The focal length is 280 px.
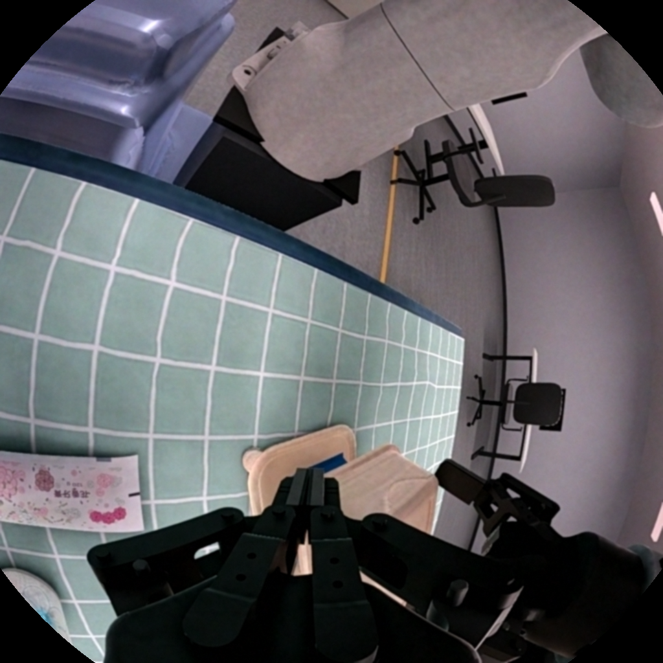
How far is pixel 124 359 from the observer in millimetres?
132

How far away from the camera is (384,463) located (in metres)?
0.19

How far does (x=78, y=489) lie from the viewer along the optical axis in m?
0.09

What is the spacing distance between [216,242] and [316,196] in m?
0.13

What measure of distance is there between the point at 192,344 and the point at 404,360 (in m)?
0.26

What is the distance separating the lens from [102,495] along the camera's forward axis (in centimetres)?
10.3

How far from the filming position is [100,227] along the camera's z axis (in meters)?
0.12

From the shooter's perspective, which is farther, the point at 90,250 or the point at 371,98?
the point at 371,98

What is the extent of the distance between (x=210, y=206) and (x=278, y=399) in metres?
0.15

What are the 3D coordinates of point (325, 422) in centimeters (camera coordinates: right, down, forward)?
(-0.6, 8.3, 24.8)

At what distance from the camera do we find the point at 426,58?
0.351 ft

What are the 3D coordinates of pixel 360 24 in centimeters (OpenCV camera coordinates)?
(2.0, -20.8, 10.7)

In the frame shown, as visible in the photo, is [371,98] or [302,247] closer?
[371,98]

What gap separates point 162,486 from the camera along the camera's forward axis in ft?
0.46

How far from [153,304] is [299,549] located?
181mm

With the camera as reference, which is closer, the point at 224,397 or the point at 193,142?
the point at 224,397

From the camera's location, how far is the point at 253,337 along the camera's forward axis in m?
0.20

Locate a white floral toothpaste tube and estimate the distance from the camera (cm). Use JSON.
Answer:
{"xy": [78, 496], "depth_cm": 8.9}
